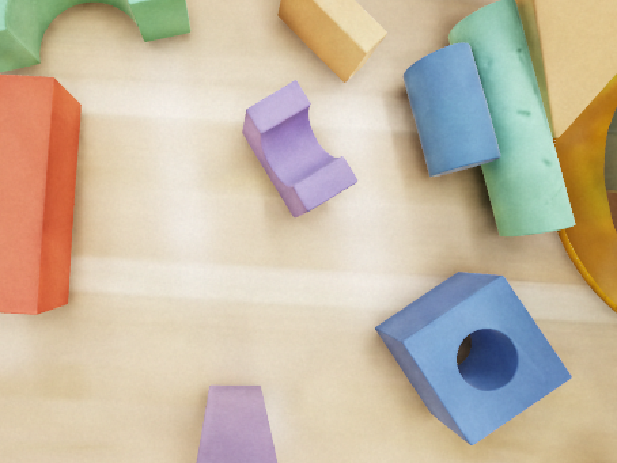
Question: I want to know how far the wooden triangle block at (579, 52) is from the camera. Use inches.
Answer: It's roughly 9.3 in from the lens.

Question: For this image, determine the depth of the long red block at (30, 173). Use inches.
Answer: It's about 6.1 in away.

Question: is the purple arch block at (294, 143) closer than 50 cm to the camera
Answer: yep

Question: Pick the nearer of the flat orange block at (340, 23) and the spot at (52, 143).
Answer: The spot at (52, 143) is closer to the camera.

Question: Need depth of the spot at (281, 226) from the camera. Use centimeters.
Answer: It's about 23.6 cm away.

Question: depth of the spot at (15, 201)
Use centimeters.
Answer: The depth is 15.2 cm.

